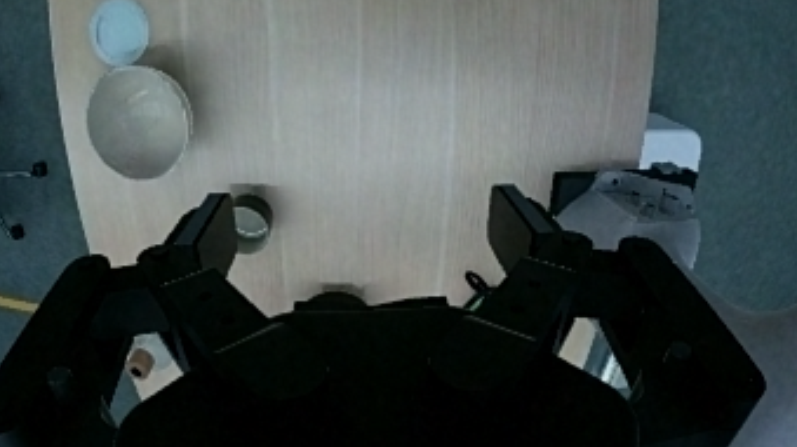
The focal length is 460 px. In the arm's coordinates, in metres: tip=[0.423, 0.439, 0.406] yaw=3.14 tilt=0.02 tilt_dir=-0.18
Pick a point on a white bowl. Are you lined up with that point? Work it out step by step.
White bowl: pixel (132, 142)
Where the gripper would land: (359, 74)
Error right in the picture ≈ -0.247 m
Error up in the picture ≈ -0.057 m
Picture right, in the arm's axes = (cos(yaw), sin(yaw)) = (cos(3.14), sin(3.14)) = (-1.000, 0.002)
Picture up, in the arm's axes = (-sin(yaw), cos(yaw)) = (-0.002, -1.000)
Move = error right · picture right + error up · picture up = -0.247 · (-1.000, 0.002) + (-0.057) · (-0.002, -1.000) = (0.247, 0.057) m
Target = tip + move = (0.423, 0.439) + (0.247, 0.057) = (0.670, 0.496) m
Length of the move = √(0.247² + 0.057²) = 0.253 m
Lined up (within 0.02 m)? 0.253 ≥ 0.02, so no
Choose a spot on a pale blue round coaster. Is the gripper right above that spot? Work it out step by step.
Pale blue round coaster: pixel (114, 45)
Where the gripper would land: (359, 74)
Error right in the picture ≈ -0.264 m
Error up in the picture ≈ 0.048 m
Picture right, in the arm's axes = (cos(yaw), sin(yaw)) = (cos(3.14), sin(3.14)) = (-1.000, 0.002)
Picture up, in the arm's axes = (-sin(yaw), cos(yaw)) = (-0.002, -1.000)
Move = error right · picture right + error up · picture up = -0.264 · (-1.000, 0.002) + 0.048 · (-0.002, -1.000) = (0.264, -0.049) m
Target = tip + move = (0.423, 0.439) + (0.264, -0.049) = (0.687, 0.390) m
Length of the move = √(0.264² + (-0.049)²) = 0.269 m
Lined up (within 0.02 m)? 0.269 ≥ 0.02, so no
